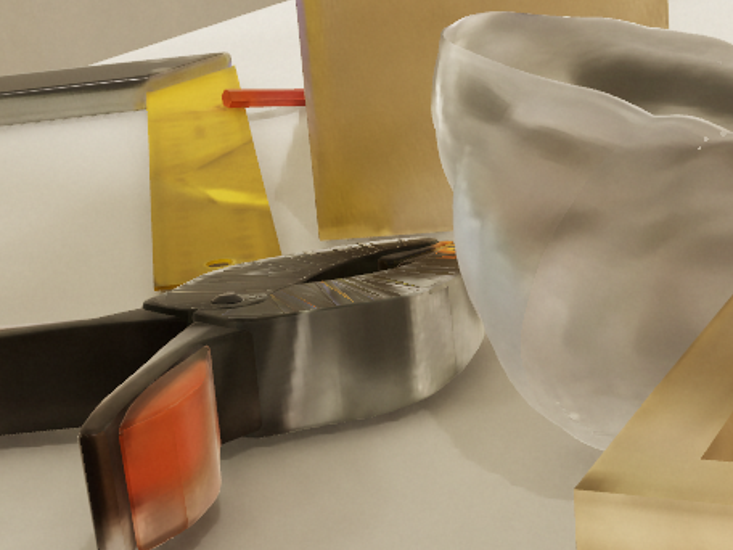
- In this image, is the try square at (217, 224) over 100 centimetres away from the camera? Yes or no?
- no
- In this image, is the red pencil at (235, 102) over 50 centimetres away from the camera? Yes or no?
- yes
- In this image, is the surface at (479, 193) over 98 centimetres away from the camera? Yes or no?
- no
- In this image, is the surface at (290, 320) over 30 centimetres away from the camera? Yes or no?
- yes
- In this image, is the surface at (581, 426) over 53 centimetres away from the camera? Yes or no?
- no
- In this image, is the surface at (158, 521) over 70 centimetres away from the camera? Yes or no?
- no
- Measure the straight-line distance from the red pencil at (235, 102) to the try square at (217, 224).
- Around 16.1 centimetres, point to point.
